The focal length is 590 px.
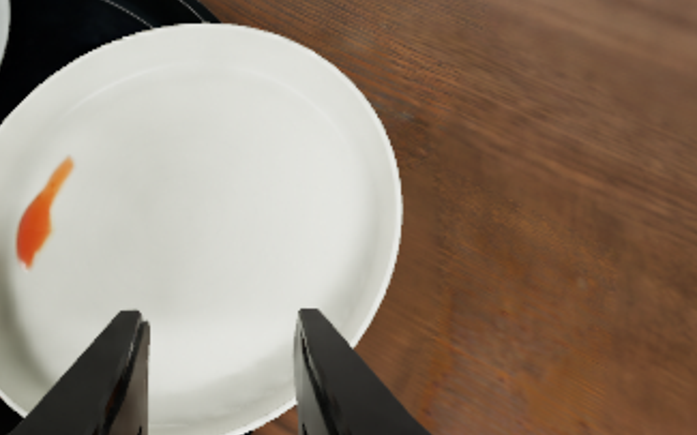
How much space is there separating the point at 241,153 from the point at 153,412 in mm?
112

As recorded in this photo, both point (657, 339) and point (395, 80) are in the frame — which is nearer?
point (657, 339)

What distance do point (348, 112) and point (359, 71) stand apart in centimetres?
7.5

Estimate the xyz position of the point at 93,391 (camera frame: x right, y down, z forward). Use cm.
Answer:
(-3.1, 2.1, 6.9)

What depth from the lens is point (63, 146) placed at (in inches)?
10.23

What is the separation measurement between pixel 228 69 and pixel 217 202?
71 mm

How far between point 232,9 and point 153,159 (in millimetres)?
117

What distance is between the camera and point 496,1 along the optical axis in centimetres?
36.0

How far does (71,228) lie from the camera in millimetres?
243

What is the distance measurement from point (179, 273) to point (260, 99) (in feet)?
0.293

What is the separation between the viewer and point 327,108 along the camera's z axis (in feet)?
0.862

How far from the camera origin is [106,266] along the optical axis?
236 mm

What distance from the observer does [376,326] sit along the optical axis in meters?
0.265

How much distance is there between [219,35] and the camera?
0.872ft

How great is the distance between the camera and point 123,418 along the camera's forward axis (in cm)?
7.2

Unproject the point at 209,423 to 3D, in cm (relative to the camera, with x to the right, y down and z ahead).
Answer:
(-5.0, 7.2, 20.9)

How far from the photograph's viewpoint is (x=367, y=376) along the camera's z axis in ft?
0.259

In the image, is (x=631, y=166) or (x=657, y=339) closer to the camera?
(x=657, y=339)

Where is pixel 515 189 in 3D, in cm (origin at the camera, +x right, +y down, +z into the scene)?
(7.7, -1.5, 30.7)
